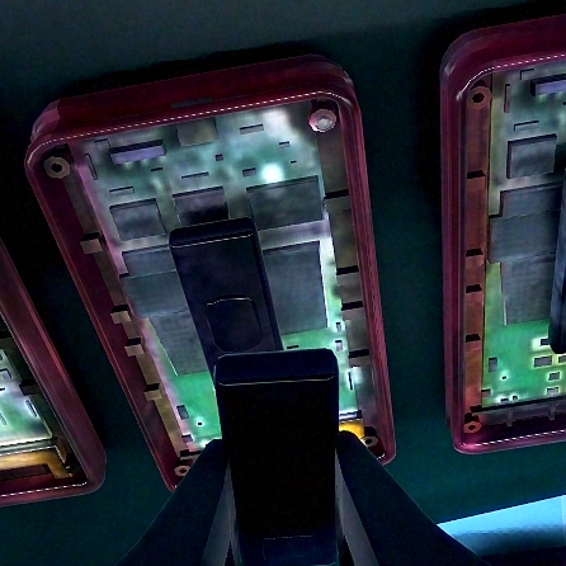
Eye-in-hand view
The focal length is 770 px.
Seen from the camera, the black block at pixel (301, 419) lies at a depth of 101 millimetres.
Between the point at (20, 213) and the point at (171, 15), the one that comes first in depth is the point at (171, 15).
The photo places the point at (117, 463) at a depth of 208 millimetres.
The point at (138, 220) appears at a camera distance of 141 millimetres.
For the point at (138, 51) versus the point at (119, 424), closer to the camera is the point at (138, 51).
